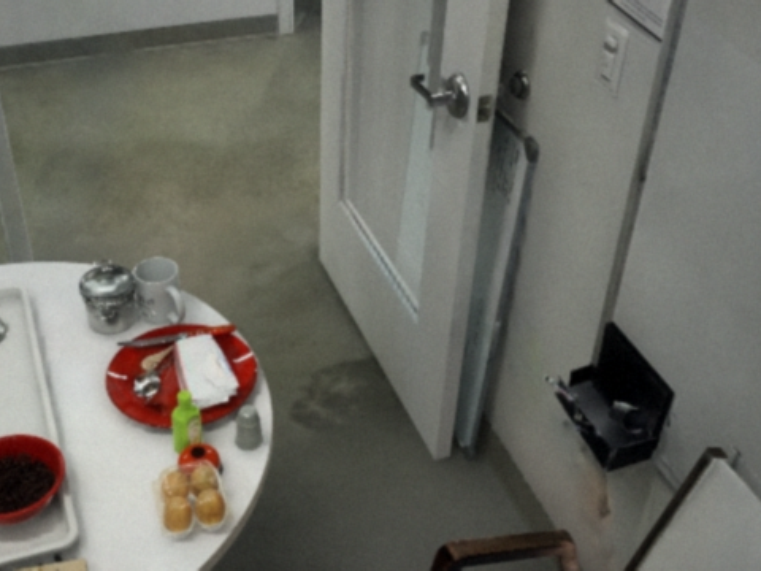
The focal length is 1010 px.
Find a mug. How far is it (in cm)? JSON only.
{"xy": [148, 286], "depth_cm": 180.4}
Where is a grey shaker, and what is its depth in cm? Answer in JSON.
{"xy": [251, 419], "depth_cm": 157.8}
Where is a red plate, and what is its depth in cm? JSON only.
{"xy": [116, 376], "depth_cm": 171.9}
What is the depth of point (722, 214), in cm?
151.3
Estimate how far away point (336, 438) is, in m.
2.64
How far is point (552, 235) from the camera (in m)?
2.06
